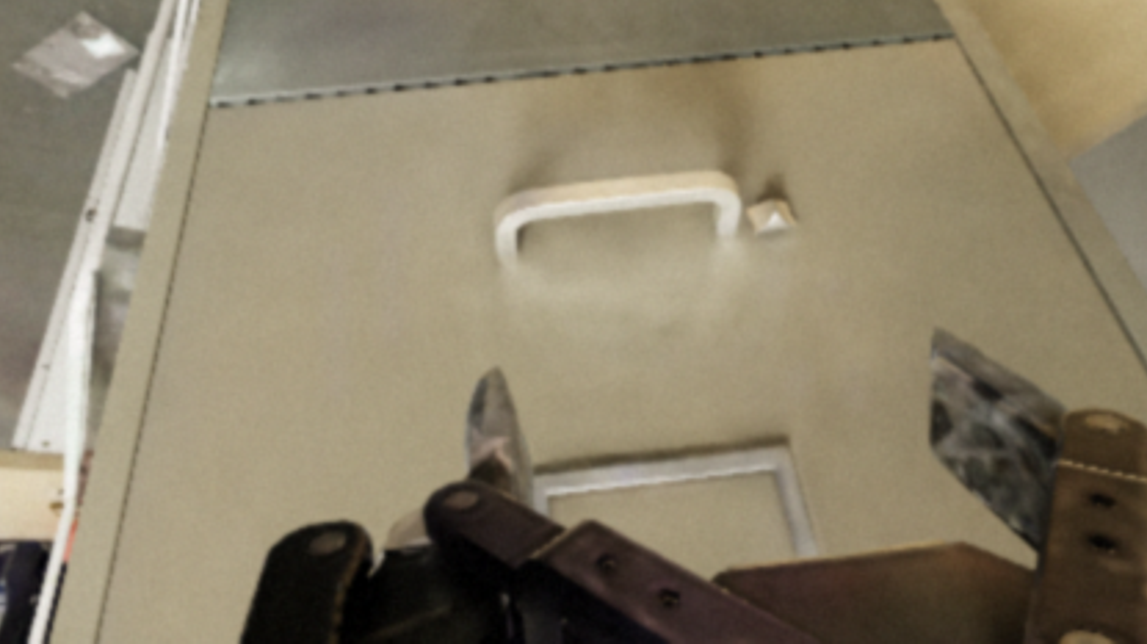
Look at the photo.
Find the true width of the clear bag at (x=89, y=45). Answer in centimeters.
13 cm
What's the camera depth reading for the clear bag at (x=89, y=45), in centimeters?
152 cm
